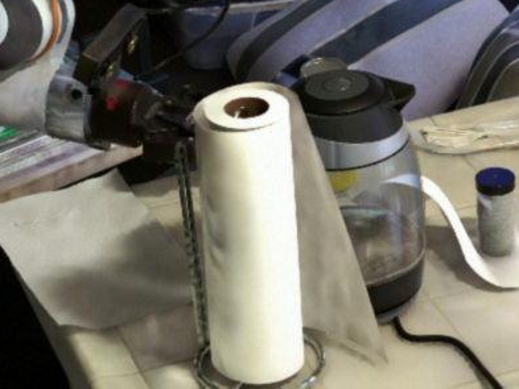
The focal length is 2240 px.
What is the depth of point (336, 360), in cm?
219.6
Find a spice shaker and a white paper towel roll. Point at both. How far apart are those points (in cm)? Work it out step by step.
Spice shaker: pixel (497, 216), depth: about 230.8 cm
White paper towel roll: pixel (255, 321), depth: about 212.4 cm
Offset in the image plane: about 27.4 cm
Depth offset = 230.8 - 212.4 = 18.4 cm
Straight-line distance = sqrt(offset in the image plane^2 + depth offset^2) = sqrt(27.4^2 + 18.4^2) = 33.0 cm
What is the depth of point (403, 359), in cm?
218.6
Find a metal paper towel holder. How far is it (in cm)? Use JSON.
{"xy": [200, 329], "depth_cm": 221.5}
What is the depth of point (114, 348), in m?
2.25
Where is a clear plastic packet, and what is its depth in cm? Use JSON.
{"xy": [472, 133], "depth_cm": 255.7}
